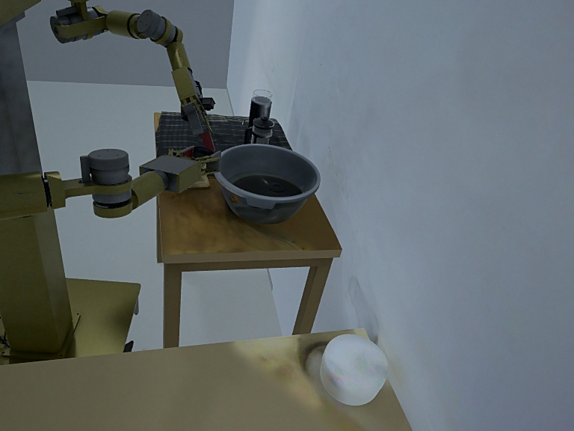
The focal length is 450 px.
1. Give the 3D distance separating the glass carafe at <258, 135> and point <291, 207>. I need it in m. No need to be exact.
0.4
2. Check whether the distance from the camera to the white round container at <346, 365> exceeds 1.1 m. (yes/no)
No
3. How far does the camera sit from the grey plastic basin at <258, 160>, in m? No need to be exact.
1.5
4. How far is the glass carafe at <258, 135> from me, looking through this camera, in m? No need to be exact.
1.5
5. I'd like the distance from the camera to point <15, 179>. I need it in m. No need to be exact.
0.7
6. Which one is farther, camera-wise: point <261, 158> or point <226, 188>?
point <261, 158>
